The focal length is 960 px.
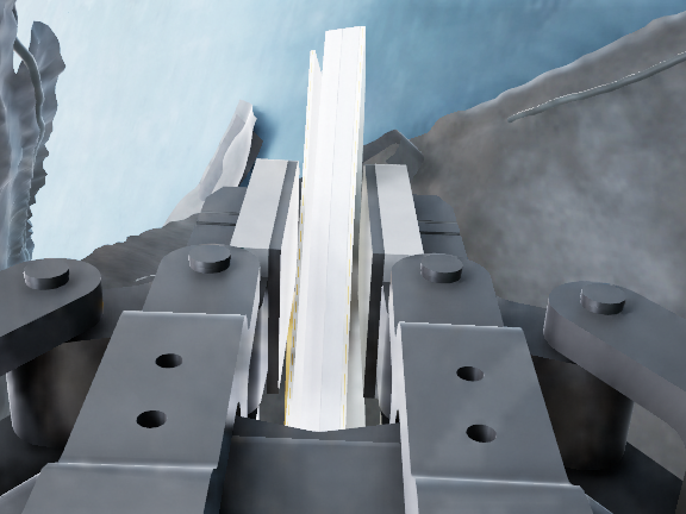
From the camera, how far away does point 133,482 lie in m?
0.067

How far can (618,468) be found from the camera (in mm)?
115

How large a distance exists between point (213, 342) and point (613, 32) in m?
0.185

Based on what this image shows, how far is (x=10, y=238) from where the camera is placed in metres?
0.306

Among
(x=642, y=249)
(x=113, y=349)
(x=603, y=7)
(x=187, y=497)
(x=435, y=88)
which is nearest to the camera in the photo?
(x=187, y=497)

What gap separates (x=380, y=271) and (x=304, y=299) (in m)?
0.022

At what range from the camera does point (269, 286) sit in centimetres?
12.5

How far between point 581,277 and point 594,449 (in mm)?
107

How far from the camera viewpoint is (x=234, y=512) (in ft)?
0.254

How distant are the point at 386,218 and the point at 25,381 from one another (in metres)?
0.052

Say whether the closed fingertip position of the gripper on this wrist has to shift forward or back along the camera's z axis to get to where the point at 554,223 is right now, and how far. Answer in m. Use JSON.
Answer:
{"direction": "forward", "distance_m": 0.065}

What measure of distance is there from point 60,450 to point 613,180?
140 millimetres

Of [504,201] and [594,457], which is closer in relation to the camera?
[594,457]

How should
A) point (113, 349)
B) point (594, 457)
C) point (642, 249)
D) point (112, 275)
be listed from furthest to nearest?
point (112, 275)
point (642, 249)
point (594, 457)
point (113, 349)

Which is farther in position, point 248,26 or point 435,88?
point 248,26

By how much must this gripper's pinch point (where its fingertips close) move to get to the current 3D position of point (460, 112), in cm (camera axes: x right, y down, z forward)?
(3.3, -3.4, 9.8)

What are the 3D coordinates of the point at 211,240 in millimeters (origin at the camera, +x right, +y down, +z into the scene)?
(-18, -2, 133)

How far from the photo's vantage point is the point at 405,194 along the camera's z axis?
0.464 feet

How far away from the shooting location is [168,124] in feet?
1.371

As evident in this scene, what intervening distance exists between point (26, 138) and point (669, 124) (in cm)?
15.3

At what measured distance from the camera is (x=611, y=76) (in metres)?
0.212

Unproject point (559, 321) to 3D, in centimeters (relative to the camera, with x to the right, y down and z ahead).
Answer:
(2.4, 0.7, 10.8)

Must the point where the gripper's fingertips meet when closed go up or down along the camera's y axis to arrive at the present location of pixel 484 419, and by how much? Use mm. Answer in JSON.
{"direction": "down", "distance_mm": 17}

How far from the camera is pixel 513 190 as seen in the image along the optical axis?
22.6 centimetres

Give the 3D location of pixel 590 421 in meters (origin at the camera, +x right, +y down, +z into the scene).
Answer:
(0.028, 0.019, 0.111)

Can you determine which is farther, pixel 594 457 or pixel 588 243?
pixel 588 243

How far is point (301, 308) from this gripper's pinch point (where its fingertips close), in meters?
0.018
